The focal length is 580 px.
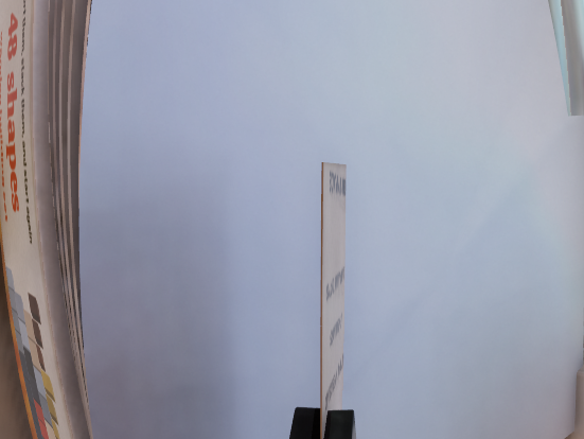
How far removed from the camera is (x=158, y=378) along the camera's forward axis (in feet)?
0.510

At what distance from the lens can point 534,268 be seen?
0.947 feet

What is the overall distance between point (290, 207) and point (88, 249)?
6.7 cm

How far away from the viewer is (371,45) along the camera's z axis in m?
0.204

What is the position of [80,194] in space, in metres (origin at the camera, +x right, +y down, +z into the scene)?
(-0.053, -0.005, 0.139)

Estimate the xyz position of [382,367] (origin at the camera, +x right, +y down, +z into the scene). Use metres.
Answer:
(0.033, 0.057, 0.215)

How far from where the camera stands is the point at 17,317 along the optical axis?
183 mm

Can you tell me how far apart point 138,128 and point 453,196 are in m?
0.143

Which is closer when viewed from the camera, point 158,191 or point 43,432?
point 158,191

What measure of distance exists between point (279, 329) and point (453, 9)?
0.160m

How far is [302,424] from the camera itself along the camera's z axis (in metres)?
0.116

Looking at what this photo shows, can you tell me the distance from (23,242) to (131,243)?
0.132 feet

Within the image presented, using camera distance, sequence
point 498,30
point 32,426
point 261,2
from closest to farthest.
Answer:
point 261,2 < point 32,426 < point 498,30

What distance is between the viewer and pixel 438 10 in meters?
0.232

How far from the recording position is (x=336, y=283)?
0.132 metres

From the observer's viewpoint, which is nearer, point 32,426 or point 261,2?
point 261,2

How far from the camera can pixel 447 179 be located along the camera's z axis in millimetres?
237
